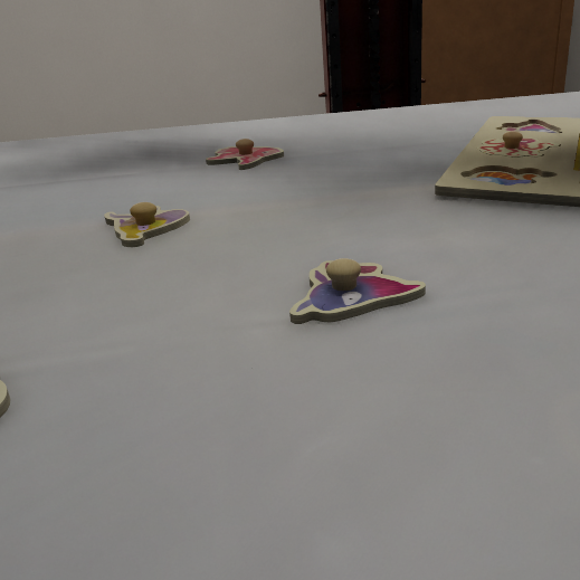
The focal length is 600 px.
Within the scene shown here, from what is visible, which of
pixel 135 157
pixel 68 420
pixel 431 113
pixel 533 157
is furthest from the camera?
pixel 431 113

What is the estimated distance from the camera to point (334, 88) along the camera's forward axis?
0.869m

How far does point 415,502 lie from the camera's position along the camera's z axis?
0.138 meters

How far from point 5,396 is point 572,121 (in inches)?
18.05

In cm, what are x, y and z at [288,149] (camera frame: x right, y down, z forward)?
(0.0, -11.1, 48.1)

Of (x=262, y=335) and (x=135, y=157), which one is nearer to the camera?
(x=262, y=335)

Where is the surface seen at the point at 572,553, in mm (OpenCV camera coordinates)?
(59, 55, 120)

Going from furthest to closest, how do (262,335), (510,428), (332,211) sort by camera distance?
(332,211), (262,335), (510,428)

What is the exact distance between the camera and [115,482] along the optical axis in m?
0.155

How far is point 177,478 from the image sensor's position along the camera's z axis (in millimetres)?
154

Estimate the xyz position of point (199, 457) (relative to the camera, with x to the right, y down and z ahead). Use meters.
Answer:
(-0.024, 0.044, 0.160)

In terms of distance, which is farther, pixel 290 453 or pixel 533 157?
pixel 533 157

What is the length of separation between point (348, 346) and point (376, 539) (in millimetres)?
82

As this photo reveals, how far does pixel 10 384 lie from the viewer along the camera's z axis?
0.662ft

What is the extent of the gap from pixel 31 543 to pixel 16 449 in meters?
0.038

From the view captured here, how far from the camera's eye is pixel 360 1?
0.859 metres

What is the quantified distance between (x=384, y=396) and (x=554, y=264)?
119 mm

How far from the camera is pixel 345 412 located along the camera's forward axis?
0.561 feet

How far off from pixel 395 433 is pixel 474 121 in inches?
17.28

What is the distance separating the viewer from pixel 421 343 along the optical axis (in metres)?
0.201

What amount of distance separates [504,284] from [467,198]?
114 mm

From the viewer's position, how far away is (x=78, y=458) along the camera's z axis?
0.541 ft

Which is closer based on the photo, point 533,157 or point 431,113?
point 533,157
